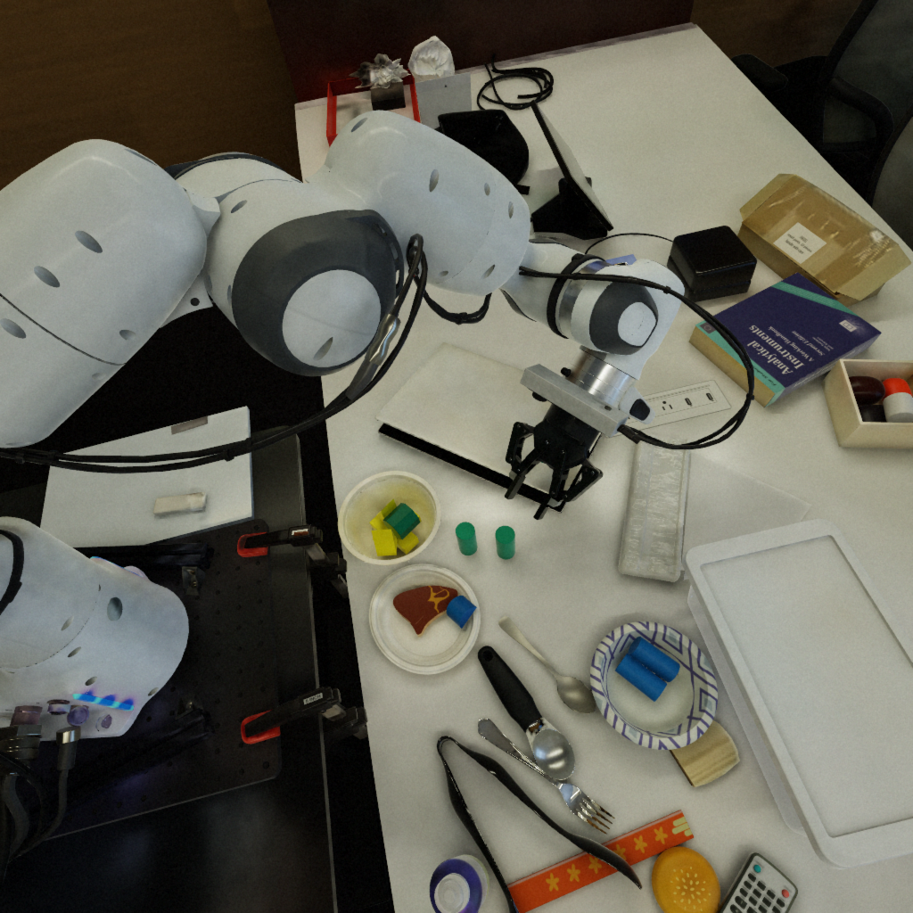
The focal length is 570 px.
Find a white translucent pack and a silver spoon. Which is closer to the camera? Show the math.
White translucent pack: at (640, 554), depth ≈ 82.0 cm
Silver spoon: at (581, 695), depth ≈ 74.4 cm
Compare the depths: 74.4 < 82.0
Answer: silver spoon
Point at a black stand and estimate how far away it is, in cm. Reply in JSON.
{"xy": [564, 213], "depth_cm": 120.7}
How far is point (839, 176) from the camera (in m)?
1.274
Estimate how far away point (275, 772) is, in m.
0.589
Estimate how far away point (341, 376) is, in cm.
109.2
